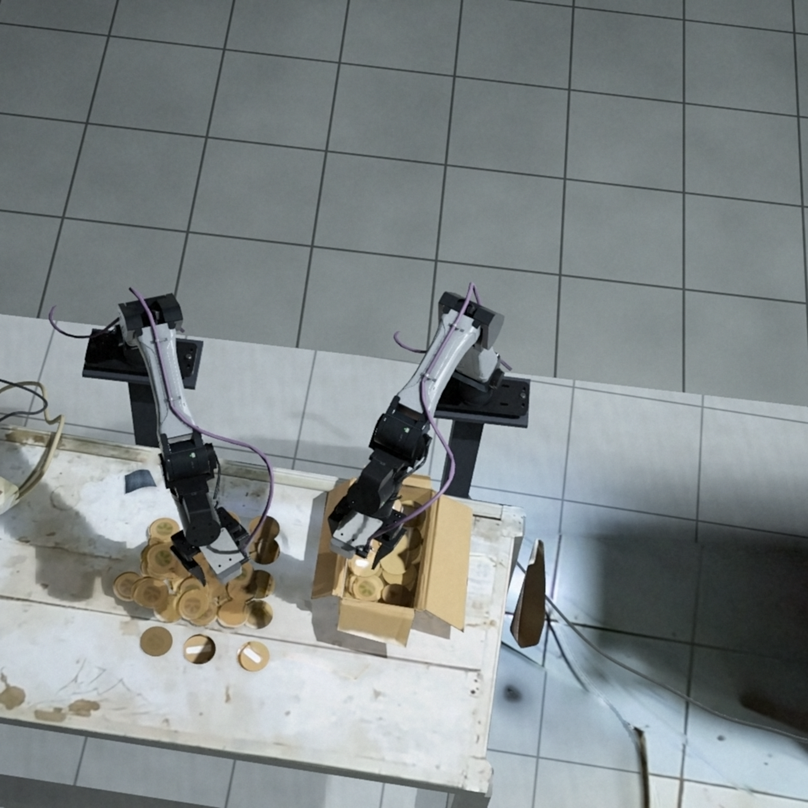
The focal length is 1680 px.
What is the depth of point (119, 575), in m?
2.894
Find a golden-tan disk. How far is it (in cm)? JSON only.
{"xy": [164, 558], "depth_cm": 290.4}
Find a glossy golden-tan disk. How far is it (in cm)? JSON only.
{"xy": [251, 656], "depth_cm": 283.3}
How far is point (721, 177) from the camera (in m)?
4.243
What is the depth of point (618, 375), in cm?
390.4
